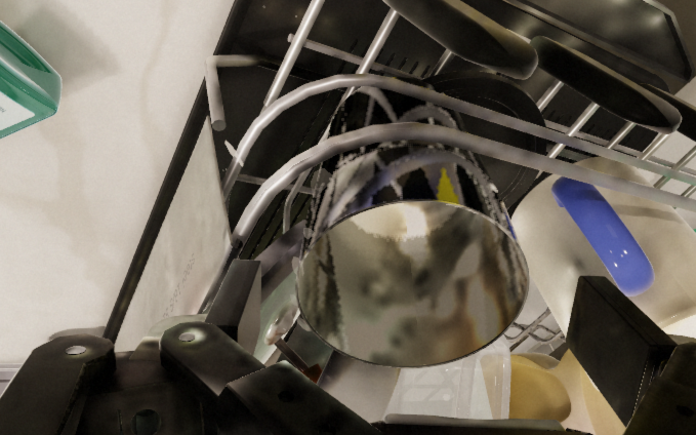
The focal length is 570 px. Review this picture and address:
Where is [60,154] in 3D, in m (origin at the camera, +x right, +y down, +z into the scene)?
(-0.147, -0.032, 0.292)

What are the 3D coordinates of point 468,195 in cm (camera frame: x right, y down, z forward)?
(3.2, -0.6, 15.3)

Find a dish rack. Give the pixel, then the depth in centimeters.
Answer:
(161, 291), 23.5 centimeters

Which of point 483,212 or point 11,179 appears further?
point 11,179

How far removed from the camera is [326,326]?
183 millimetres

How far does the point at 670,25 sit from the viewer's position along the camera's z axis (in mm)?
319

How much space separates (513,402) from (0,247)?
1.246 feet

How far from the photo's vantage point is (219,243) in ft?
0.597

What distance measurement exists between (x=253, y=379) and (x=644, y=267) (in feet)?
0.637

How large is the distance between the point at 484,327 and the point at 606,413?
0.798 ft

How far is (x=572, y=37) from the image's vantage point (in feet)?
1.005

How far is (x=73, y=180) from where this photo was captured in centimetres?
30.6

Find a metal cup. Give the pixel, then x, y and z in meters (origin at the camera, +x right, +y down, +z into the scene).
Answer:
(446,234), at (0.038, 0.007, 0.224)

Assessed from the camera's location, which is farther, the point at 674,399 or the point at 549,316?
the point at 549,316

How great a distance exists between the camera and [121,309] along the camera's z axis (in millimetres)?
382

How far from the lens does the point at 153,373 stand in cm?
10.5

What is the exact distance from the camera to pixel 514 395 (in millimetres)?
459

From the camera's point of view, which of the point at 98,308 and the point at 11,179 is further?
the point at 98,308

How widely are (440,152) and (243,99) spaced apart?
0.487 feet
